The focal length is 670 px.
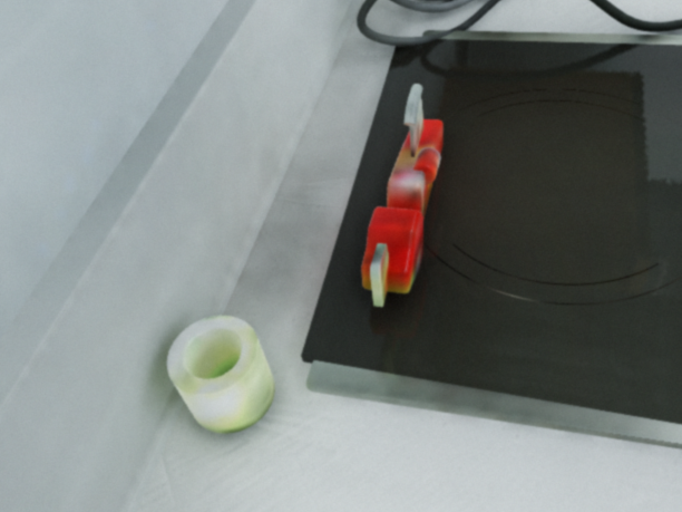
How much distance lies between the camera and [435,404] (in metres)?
0.306

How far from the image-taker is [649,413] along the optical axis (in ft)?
0.949

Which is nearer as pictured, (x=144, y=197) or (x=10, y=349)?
(x=10, y=349)

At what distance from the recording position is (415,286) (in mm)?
351

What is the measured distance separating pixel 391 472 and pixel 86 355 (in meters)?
0.137

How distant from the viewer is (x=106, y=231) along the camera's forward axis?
0.882 feet

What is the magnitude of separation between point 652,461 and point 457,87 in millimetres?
273

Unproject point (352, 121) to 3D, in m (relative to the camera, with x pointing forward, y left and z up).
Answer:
(0.458, -0.008, 0.092)

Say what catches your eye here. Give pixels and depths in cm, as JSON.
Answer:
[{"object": "pale green roll", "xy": [218, 374], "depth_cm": 33.3}]

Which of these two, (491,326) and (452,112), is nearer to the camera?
(491,326)

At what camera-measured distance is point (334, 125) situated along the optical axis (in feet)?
1.500

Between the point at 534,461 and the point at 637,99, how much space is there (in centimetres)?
25.5

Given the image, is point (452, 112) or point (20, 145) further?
point (452, 112)

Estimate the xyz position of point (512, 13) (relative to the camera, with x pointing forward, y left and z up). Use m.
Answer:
(0.519, -0.132, 0.187)

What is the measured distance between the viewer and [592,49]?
0.467m

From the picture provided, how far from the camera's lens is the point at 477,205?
38.4 cm

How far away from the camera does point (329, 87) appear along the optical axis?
48.7 centimetres
